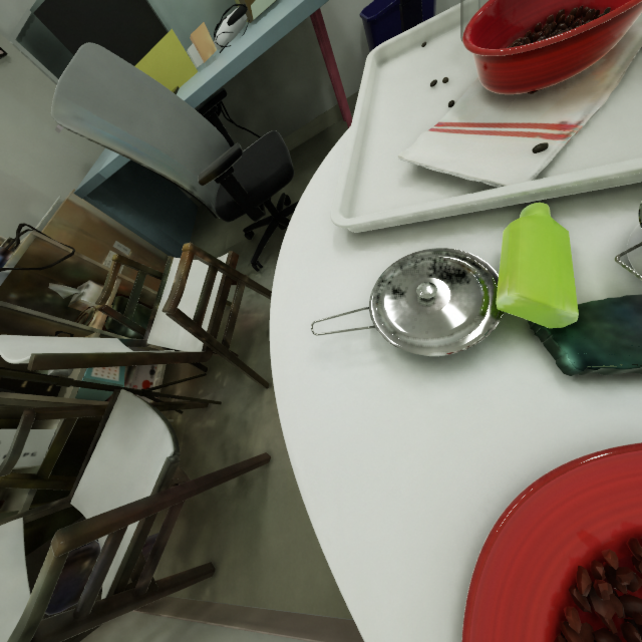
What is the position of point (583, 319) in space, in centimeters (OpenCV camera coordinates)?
(17.4, -0.1, 15.0)

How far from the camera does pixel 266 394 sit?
1.10 m

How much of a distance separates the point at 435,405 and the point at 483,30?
44.0 cm

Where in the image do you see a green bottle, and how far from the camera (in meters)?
(547, 253), 0.162 meters

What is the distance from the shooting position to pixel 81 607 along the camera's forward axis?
50.1 cm

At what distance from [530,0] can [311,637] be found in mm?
1315

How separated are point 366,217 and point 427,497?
259 millimetres

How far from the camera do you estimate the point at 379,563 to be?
0.16m

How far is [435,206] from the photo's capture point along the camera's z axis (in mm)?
220

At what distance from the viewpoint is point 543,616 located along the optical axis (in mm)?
112

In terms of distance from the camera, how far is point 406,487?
0.547ft

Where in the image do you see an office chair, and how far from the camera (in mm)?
[128,129], 944 mm

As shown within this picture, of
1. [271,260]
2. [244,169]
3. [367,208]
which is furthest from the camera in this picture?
[271,260]

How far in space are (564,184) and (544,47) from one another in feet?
0.48

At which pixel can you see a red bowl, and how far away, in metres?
(514, 70), 0.234 metres

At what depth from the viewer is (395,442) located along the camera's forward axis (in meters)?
0.18

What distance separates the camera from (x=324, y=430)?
0.21 metres

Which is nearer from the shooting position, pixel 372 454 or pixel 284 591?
pixel 372 454

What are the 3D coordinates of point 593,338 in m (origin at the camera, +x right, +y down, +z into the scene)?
(0.174, 0.011, 0.144)

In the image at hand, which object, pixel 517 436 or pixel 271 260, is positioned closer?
pixel 517 436
